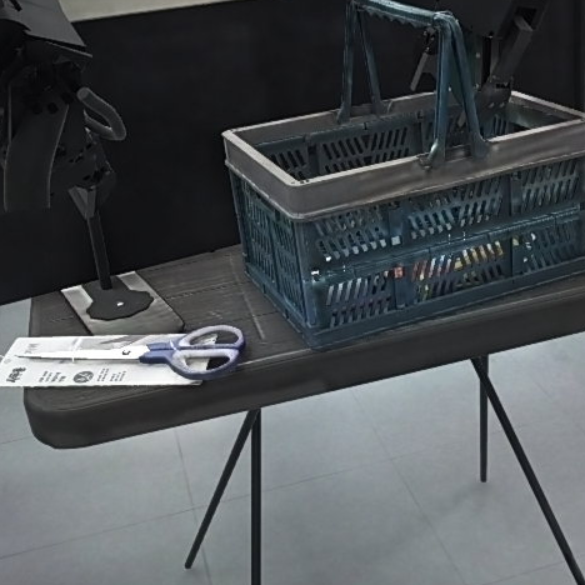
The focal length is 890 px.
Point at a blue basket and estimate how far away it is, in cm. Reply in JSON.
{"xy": [371, 250], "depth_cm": 75.4}
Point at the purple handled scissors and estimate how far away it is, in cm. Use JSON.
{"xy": [55, 359], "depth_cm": 77.4}
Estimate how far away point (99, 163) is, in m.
0.572
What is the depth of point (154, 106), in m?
0.895
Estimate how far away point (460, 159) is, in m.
0.758
